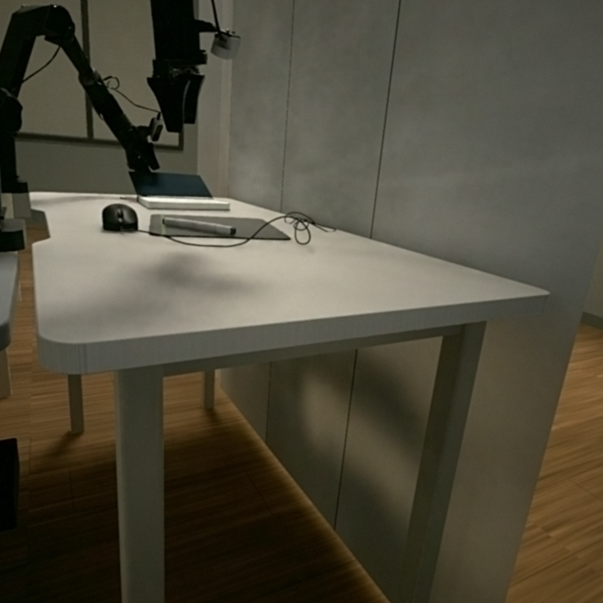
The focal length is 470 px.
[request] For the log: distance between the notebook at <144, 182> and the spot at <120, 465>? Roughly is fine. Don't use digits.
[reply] one hundred two centimetres
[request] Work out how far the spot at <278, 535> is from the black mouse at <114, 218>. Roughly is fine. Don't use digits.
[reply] eighty-four centimetres
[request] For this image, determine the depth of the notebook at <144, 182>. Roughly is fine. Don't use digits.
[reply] one hundred thirty centimetres
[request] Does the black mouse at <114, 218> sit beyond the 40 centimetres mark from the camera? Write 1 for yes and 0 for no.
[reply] 1
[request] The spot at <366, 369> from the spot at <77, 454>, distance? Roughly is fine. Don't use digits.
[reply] ninety-four centimetres
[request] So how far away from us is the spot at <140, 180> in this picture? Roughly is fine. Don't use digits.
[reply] one hundred thirty-one centimetres
